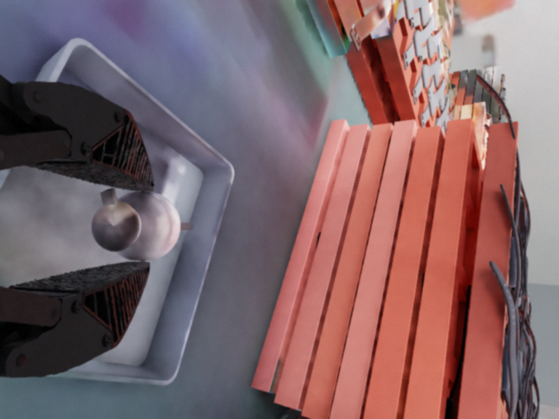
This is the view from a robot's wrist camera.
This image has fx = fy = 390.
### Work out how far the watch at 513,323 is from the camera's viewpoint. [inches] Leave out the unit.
11.4

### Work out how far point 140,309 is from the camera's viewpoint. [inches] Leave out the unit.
10.1

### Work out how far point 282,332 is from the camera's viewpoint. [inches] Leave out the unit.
14.9

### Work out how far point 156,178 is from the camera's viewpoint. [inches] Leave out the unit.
10.6

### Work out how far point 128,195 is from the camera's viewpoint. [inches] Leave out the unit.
7.5

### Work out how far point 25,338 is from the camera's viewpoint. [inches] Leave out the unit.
4.3

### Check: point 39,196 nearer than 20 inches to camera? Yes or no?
Yes.

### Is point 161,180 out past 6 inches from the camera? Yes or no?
Yes.

